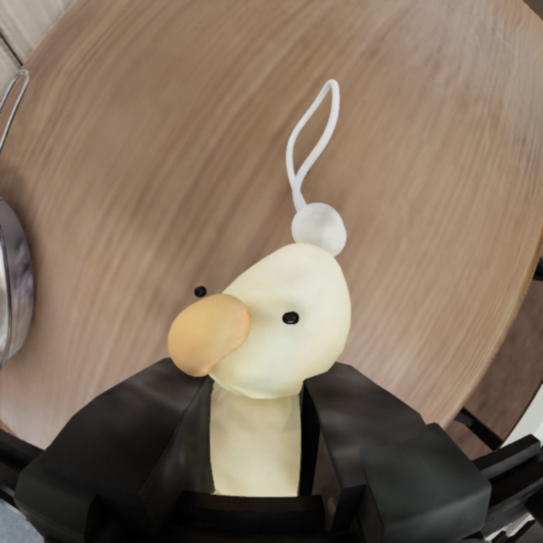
how far ahead along the gripper direction is the silver pan located at 8,232 Answer: In the gripper's forward direction, the gap from the tips to the silver pan located at 8,232 measures 0.026 meters.
How far do I need to slide sideways to line up with the silver pan located at 8,232? Answer: Lining my fingers up with the silver pan located at 8,232 takes a sideways move of 0.119 meters to the left.
To have my jaws aim straight at the silver pan located at 8,232, which way in my camera view: up or down? Answer: In the camera picture, the vertical way to aim at the silver pan located at 8,232 is up.
